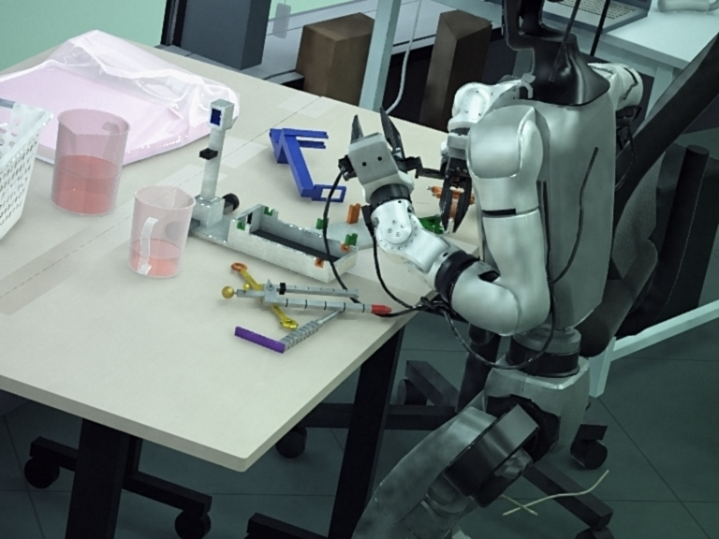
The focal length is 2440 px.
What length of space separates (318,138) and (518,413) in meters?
0.622

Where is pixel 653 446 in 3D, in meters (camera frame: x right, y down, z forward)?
(0.559, 0.337, 4.633)

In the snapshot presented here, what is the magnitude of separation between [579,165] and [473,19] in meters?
2.249

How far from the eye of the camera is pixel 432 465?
2.980m

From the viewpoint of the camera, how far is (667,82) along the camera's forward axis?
14.913 feet

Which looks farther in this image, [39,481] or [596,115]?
[39,481]

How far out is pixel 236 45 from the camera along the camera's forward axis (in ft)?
15.932

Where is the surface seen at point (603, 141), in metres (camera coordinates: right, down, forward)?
(0.297, -0.156, 2.973)

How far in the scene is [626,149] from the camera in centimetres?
381.2

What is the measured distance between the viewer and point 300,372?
282.4 centimetres

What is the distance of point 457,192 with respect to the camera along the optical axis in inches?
132.35

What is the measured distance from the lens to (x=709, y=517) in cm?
440.1

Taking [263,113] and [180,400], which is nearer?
[180,400]

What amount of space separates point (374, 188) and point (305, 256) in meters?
0.143

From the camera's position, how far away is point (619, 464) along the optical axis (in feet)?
14.878

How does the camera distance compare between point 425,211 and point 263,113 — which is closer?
point 425,211

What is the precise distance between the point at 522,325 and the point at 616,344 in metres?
1.981
